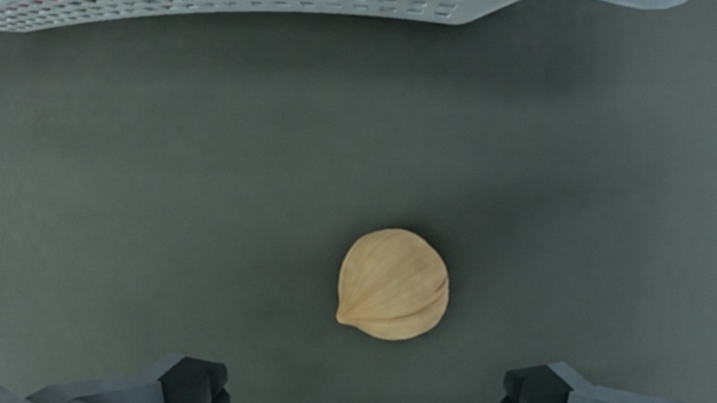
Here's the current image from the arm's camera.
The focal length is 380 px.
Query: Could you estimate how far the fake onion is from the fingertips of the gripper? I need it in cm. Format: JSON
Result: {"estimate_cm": 4.0}
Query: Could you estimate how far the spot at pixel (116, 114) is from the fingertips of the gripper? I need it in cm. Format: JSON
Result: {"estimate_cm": 17.4}
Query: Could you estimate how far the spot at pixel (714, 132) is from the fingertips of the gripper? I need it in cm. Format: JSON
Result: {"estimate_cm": 22.9}
